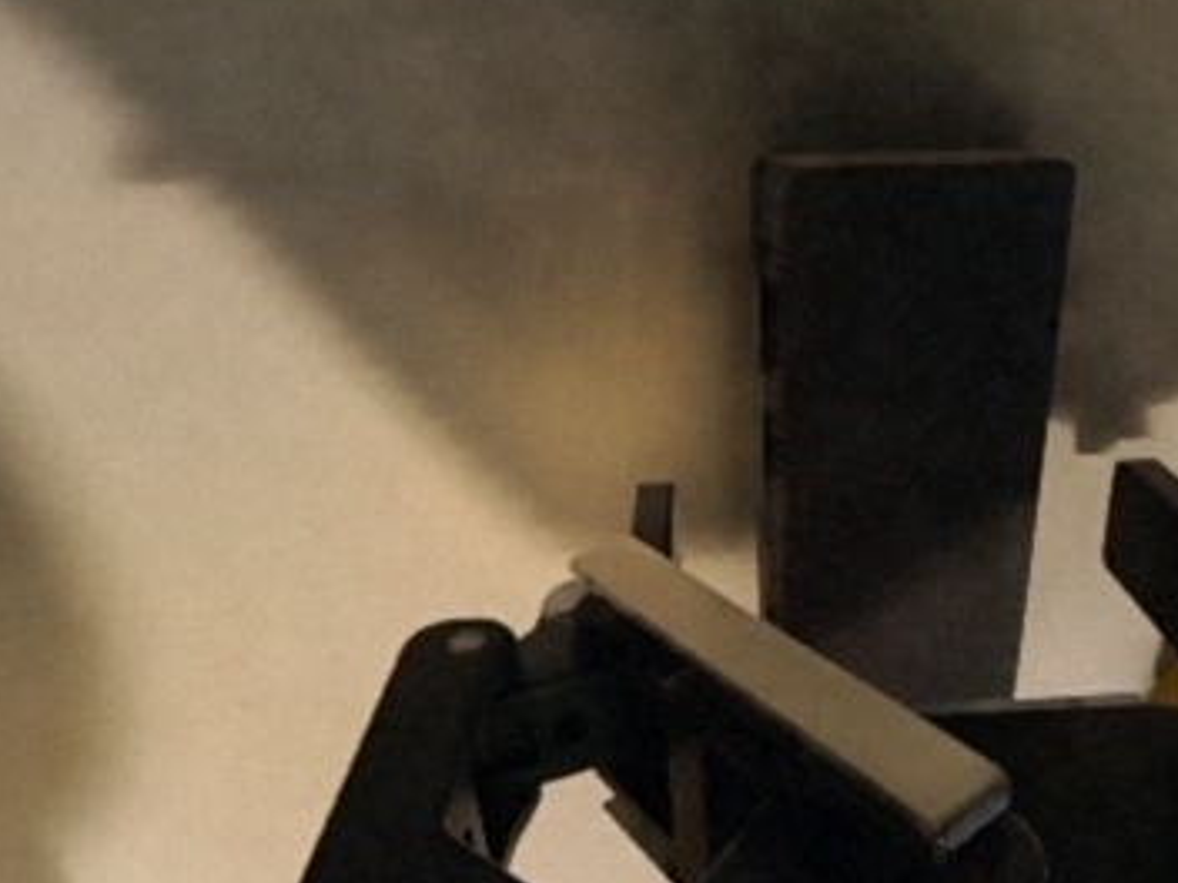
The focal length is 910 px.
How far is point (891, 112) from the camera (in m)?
0.162
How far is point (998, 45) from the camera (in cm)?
15.8
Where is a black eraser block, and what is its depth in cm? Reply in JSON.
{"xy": [955, 436], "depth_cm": 15.8}
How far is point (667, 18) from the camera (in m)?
0.155
